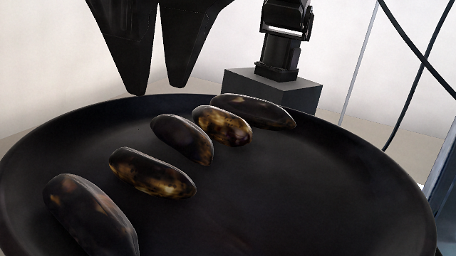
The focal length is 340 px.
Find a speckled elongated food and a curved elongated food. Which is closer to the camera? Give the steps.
Speckled elongated food: at (229, 130), depth ≈ 29.5 cm
Curved elongated food: at (159, 178), depth ≈ 21.7 cm
Comparison: 21.7 < 29.5
Closer to the camera: curved elongated food
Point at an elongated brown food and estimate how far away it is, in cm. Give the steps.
Position in the image: (172, 128)
Edge pixels: (175, 149), (194, 123)
Size in pixels = √((194 − 175)² + (149 − 123)²) = 32 px
Real size ≈ 2.7 cm
Distance from the camera = focal length × real size / size in pixels = 340 × 2.7 / 32 = 28.7 cm
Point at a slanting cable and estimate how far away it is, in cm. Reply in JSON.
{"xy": [454, 94], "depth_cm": 37.5}
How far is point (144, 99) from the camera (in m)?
0.361
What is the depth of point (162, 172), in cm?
21.9
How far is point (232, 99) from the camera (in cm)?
35.7
